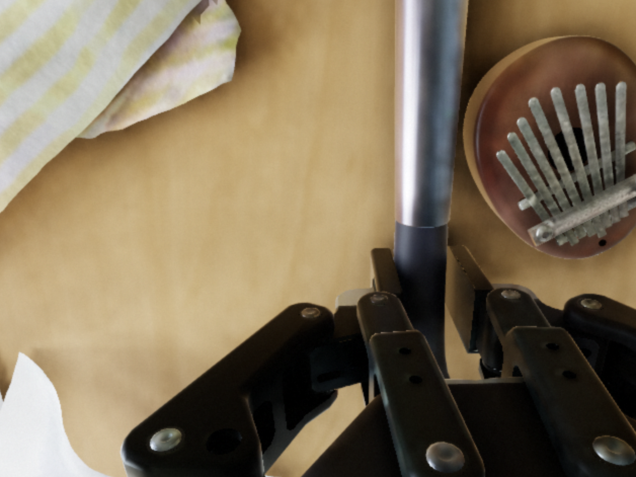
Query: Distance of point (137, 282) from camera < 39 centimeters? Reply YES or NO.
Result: YES
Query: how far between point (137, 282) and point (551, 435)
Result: They're about 15.0 centimeters apart.
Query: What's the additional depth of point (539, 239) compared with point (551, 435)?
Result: It's 6.6 centimeters deeper.
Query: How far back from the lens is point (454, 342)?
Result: Its depth is about 18.3 centimeters.
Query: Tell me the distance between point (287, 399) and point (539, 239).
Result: Just about 9.0 centimeters.
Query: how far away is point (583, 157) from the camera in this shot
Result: 13.7 centimeters from the camera.
